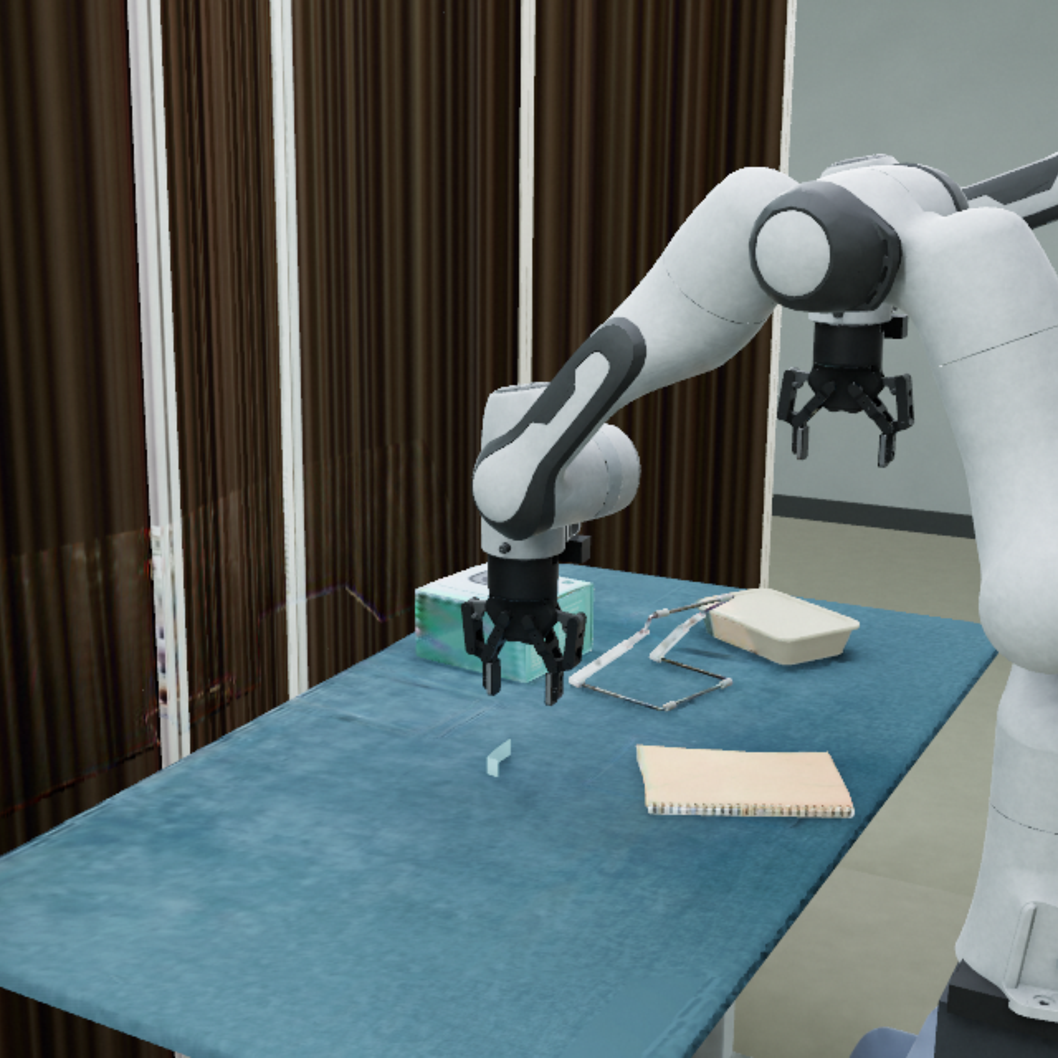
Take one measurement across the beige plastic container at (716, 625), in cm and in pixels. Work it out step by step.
True size ≈ 18.0 cm
Opposite edges: (709, 633), (842, 650)
Apparent size = √((842 - 709)² + (650 - 633)²) = 134 px
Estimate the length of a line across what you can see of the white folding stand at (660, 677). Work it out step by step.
True size ≈ 11.4 cm
Opposite edges: (646, 620), (669, 710)
Apparent size = √((669 - 646)² + (710 - 620)²) = 93 px
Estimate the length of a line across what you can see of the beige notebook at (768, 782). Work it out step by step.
True size ≈ 21.2 cm
Opposite edges: (643, 780), (844, 784)
Apparent size = √((844 - 643)² + (784 - 780)²) = 201 px
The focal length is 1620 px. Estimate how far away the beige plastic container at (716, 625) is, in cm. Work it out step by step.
Distance from the camera = focal length · true size / apparent size = 1620 · 18.0 / 134 = 217.6 cm
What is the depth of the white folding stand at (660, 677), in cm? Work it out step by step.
Distance from the camera = focal length · true size / apparent size = 1620 · 11.4 / 93 = 198.6 cm
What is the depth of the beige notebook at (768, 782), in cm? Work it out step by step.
Distance from the camera = focal length · true size / apparent size = 1620 · 21.2 / 201 = 170.9 cm
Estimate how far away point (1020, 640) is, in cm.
118.0
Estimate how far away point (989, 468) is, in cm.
123.7
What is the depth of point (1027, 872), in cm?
128.5
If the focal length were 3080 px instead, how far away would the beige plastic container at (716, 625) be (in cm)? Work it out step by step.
Distance from the camera = focal length · true size / apparent size = 3080 · 18.0 / 134 = 413.7 cm
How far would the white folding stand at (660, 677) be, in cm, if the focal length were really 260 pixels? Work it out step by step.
Distance from the camera = focal length · true size / apparent size = 260 · 11.4 / 93 = 31.9 cm
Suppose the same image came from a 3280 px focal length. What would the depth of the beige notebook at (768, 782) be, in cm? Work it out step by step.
Distance from the camera = focal length · true size / apparent size = 3280 · 21.2 / 201 = 346.0 cm
